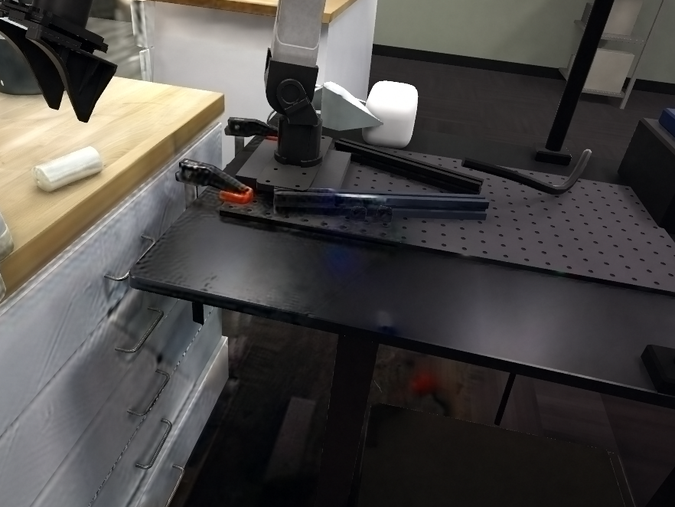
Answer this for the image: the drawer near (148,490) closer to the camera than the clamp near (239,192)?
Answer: No
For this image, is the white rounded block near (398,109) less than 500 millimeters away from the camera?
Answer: No
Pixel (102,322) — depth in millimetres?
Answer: Approx. 732 millimeters
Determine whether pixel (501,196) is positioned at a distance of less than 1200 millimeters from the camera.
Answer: Yes
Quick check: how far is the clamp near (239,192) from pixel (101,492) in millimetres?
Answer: Approx. 539 millimeters
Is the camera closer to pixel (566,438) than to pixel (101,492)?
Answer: No
